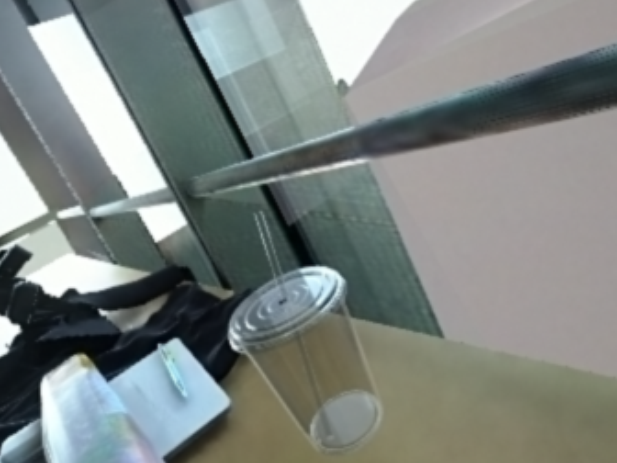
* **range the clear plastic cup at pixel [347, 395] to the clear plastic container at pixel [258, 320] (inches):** 3.2
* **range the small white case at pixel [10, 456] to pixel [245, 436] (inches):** 10.3
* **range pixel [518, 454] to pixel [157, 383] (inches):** 14.8
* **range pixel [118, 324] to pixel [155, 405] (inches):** 16.8
